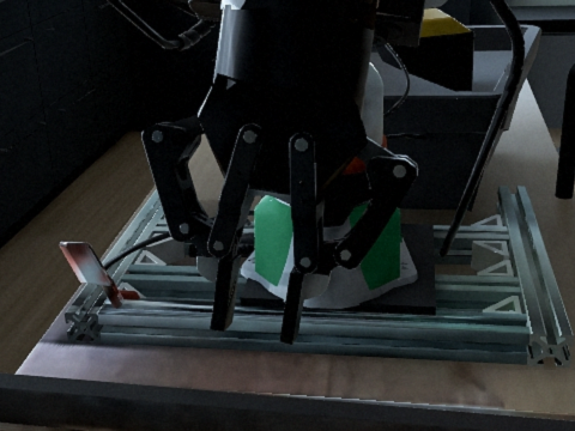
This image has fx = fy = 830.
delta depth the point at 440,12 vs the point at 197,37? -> The gap is 42.8 cm.
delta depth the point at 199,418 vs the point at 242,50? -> The gap is 19.9 cm.
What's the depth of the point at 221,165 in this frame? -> Estimated at 40.7 cm.
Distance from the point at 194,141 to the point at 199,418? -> It's about 23.8 cm.
